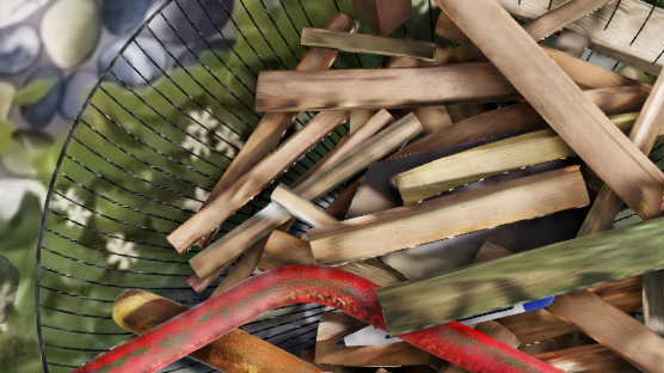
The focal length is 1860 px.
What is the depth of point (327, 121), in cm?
119.8
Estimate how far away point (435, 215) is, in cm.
113.3
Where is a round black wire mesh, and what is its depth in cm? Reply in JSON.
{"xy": [37, 303], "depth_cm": 112.7}
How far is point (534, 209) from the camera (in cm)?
113.7
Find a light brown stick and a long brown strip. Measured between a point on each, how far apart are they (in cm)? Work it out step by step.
Light brown stick: pixel (293, 144), depth ≈ 119.3 cm
Long brown strip: pixel (481, 22), depth ≈ 118.2 cm
Gap across the image ≈ 14.3 cm
Depth gap = 119.3 - 118.2 = 1.1 cm
Distance = √(gap across the image² + depth gap²) = √(14.3² + 1.1²) = 14.3 cm
